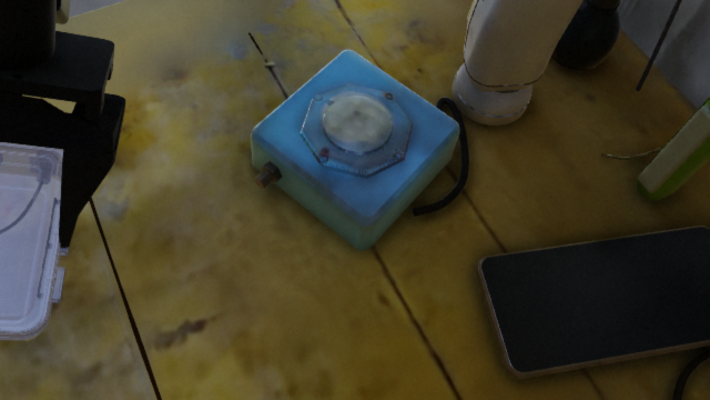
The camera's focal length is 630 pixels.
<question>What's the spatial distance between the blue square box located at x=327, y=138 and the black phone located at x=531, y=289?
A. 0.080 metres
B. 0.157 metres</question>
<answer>B. 0.157 metres</answer>
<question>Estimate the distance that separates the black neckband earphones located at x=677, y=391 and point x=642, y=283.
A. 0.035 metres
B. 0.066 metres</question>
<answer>B. 0.066 metres</answer>
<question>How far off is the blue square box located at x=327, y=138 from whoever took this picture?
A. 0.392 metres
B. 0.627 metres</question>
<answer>A. 0.392 metres</answer>
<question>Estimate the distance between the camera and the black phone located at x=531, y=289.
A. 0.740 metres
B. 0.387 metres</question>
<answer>B. 0.387 metres</answer>
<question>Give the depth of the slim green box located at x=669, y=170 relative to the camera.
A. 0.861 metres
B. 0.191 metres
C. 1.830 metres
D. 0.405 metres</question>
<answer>D. 0.405 metres</answer>
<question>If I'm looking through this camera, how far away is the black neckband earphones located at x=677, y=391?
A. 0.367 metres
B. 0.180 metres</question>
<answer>A. 0.367 metres</answer>
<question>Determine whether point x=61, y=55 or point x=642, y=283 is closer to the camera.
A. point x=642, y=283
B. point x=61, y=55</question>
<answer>B. point x=61, y=55</answer>
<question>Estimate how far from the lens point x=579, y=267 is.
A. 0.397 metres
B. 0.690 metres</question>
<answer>A. 0.397 metres</answer>
